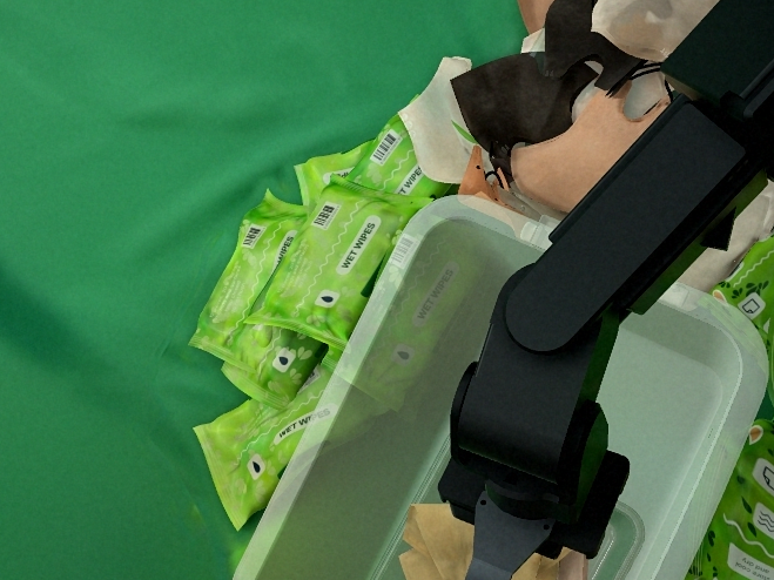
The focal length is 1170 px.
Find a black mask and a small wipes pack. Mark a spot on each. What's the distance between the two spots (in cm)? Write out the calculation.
Black mask: pixel (542, 107), depth ≈ 90.2 cm
Small wipes pack: pixel (307, 301), depth ≈ 87.2 cm
Difference in the image plane ≈ 23.2 cm
Depth difference = 90.2 - 87.2 = 3.0 cm
Distance = √(difference in the image plane² + depth difference²) = √(23.2² + 3.0²) = 23.4 cm
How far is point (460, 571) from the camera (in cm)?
81.2
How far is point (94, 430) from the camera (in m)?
0.997
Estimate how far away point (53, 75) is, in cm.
108.0
